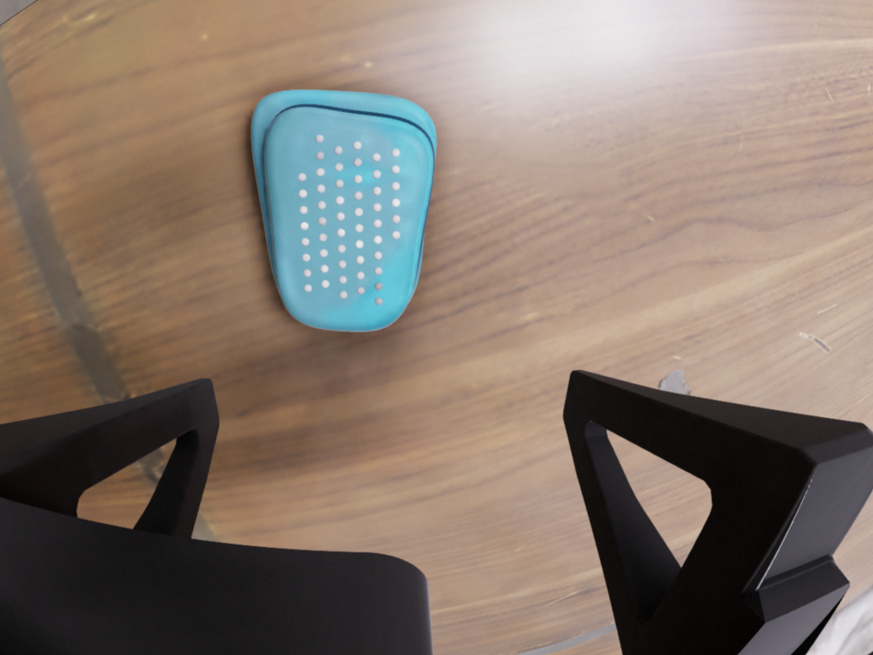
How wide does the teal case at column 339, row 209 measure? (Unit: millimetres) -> About 60 millimetres, judging by the image.
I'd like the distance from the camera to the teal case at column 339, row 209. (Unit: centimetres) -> I'd say 16.8 centimetres.
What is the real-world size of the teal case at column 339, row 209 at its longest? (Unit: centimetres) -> Estimated 8.6 centimetres.
